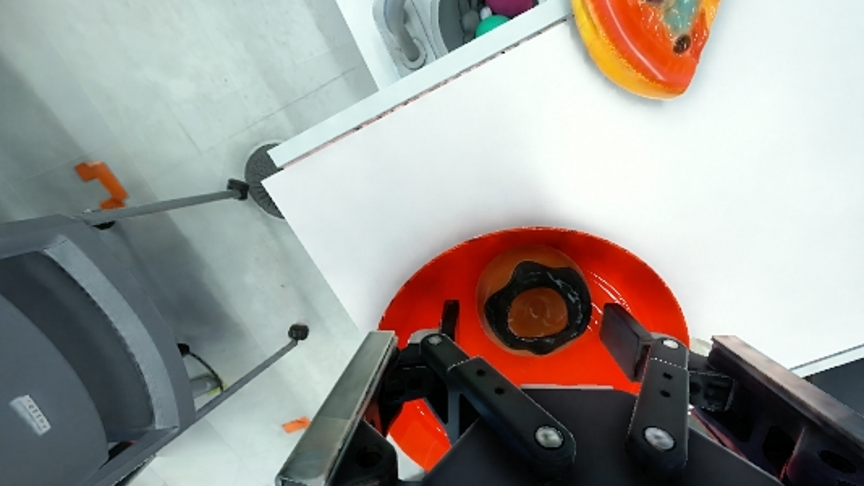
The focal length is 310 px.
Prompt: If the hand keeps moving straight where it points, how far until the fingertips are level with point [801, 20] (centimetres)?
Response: 1.3 cm

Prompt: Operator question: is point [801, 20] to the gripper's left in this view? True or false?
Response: false

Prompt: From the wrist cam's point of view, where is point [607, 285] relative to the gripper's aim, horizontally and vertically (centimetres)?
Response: 4.7 cm to the right, 1.1 cm up

